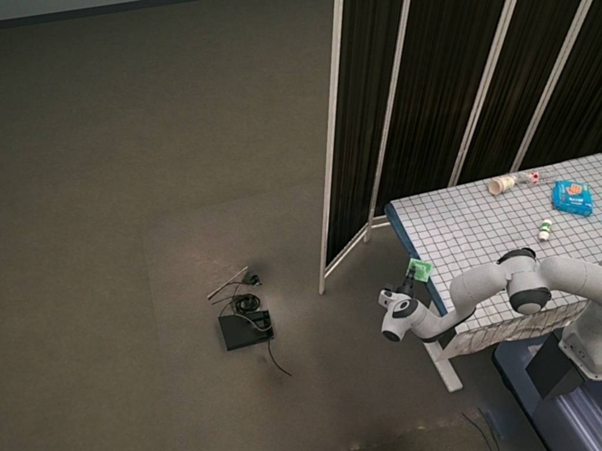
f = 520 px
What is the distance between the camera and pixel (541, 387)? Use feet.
6.9
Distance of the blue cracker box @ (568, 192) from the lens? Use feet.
7.7
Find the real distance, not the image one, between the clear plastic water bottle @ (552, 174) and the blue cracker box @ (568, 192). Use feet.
0.4
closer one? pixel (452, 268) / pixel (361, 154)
pixel (452, 268)
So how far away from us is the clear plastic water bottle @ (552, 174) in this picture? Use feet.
7.9
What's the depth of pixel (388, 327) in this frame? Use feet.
6.1
